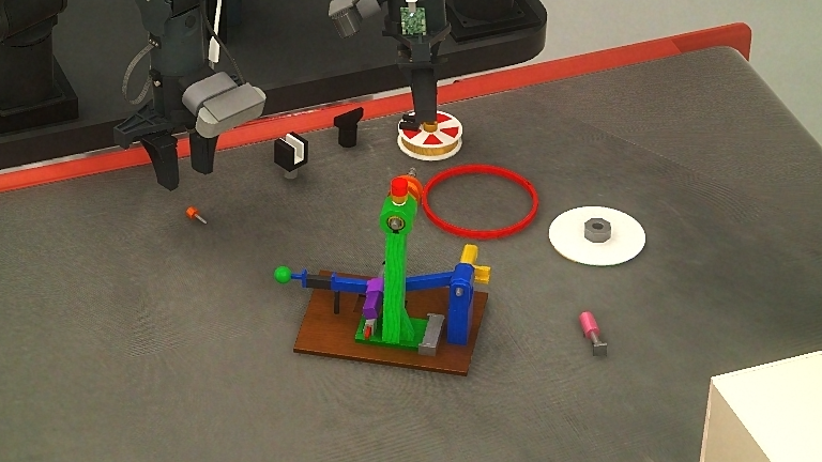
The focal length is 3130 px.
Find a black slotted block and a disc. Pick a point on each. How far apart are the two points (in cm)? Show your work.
Black slotted block: at (287, 150), depth ~ 340.9 cm
Disc: at (578, 233), depth ~ 337.7 cm
Difference across the image ~ 32.8 cm
Depth difference = 340.9 - 337.7 = 3.2 cm
Straight-line distance = sqrt(difference across the image**2 + depth difference**2) = sqrt(32.8**2 + 3.2**2) = 33.0 cm
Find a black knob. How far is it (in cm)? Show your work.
Position in the image: (348, 129)
Edge pixels: (348, 111), (348, 147)
Apparent span = 147 - 111 = 36 px
Physical span ~ 4.2 cm
Depth = focal length * physical span / apparent span = 3130 * 4.2 / 36 = 365.2 cm
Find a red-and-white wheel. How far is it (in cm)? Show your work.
Position in the image: (414, 136)
Edge pixels: (399, 135), (461, 135)
Apparent span = 461 - 399 = 62 px
Physical span ~ 6.9 cm
Depth = focal length * physical span / apparent span = 3130 * 6.9 / 62 = 348.3 cm
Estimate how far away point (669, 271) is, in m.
3.336
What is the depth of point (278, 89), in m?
3.646
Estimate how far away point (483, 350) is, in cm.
321.8
